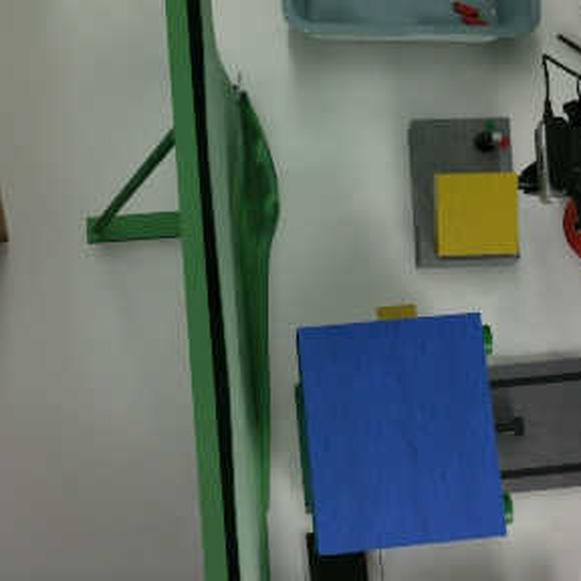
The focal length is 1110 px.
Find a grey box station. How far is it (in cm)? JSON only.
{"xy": [469, 154], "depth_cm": 132.2}
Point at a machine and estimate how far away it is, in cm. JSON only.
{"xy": [368, 430], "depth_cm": 105.9}
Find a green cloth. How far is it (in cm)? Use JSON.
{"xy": [257, 154], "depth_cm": 134.2}
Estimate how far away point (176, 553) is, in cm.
126.0
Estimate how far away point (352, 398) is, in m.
1.063
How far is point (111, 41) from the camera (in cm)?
136.2
